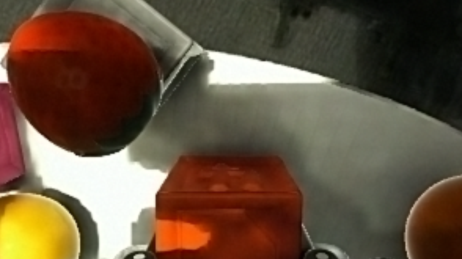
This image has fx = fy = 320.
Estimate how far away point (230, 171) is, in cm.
14.2
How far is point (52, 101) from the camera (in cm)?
8.3
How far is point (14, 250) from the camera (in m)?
0.141
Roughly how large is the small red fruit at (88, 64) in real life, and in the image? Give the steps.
Real size ≈ 4.0 cm
Edge pixels: (50, 142), (111, 20)
Size in pixels = √((111 − 50)² + (142 − 20)²) = 136 px
